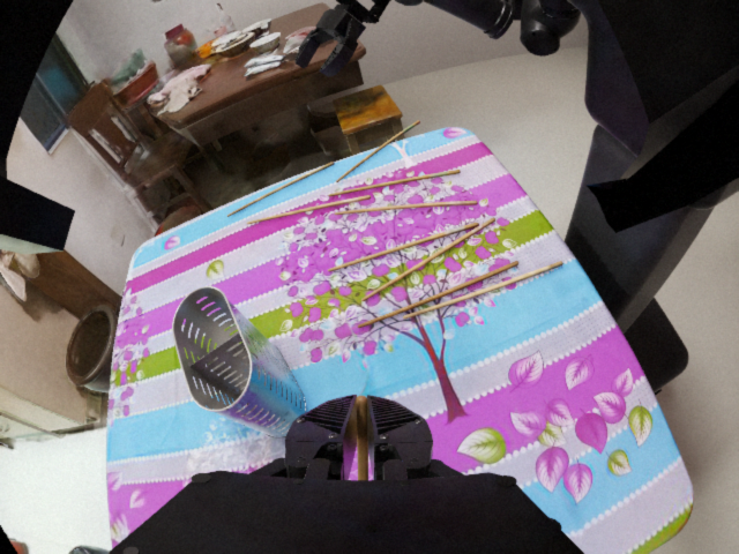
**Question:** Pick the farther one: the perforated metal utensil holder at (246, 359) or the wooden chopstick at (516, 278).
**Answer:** the wooden chopstick

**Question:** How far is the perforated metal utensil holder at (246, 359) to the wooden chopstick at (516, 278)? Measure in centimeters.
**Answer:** approx. 34.7 centimeters

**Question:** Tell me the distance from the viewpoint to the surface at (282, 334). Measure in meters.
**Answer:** approx. 0.476 meters

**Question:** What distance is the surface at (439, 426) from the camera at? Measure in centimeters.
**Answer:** approx. 36.5 centimeters

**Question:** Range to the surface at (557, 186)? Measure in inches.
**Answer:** approx. 55.1 inches

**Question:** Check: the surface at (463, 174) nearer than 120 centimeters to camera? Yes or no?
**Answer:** yes

